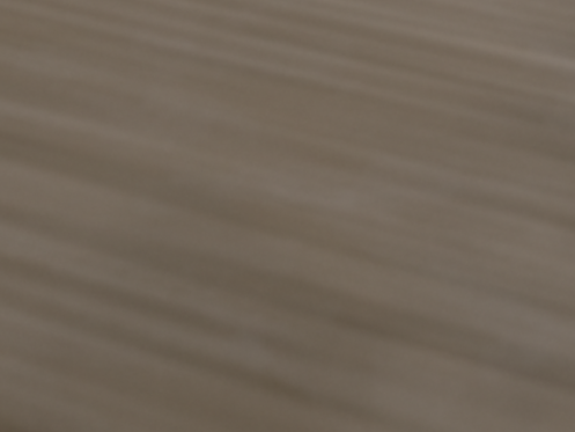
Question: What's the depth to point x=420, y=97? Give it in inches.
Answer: Roughly 7 in from the viewpoint.

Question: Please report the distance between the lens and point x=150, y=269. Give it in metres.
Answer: I'd say 0.14 m.

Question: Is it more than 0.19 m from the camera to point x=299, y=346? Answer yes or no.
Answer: no

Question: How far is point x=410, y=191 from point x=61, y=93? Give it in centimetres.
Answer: My estimate is 5 cm.

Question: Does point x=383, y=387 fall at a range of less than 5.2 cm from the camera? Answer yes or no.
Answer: no

